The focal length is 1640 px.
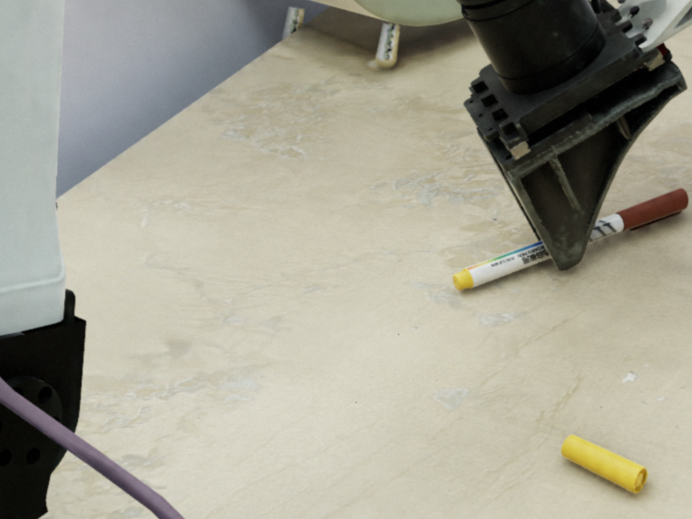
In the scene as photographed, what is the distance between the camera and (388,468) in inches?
29.38

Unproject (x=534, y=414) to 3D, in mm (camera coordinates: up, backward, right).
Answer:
(-72, -768, 88)

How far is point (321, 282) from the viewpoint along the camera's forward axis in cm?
89.6

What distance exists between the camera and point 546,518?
0.703m

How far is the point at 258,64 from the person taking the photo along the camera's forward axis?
116.8cm

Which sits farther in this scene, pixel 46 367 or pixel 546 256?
pixel 546 256

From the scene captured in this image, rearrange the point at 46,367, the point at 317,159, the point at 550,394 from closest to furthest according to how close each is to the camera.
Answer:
the point at 46,367, the point at 550,394, the point at 317,159

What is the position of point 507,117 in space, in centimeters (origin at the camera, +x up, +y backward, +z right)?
(7.1, -82.0, 8.1)

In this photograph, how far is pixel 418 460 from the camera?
74.9 centimetres

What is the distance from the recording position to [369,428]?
0.774m

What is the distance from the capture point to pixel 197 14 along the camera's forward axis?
1.195 metres

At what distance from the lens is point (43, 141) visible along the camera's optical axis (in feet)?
1.940

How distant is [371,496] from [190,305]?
0.205 metres

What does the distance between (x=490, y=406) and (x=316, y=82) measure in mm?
410

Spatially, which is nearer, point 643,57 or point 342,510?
point 342,510

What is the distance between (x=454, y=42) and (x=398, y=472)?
0.487 metres

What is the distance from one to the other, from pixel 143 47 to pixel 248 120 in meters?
0.115

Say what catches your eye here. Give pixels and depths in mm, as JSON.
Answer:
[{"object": "yellow pen cap", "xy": [629, 470], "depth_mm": 705}, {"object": "brown pen cap", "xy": [646, 215], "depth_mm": 892}]
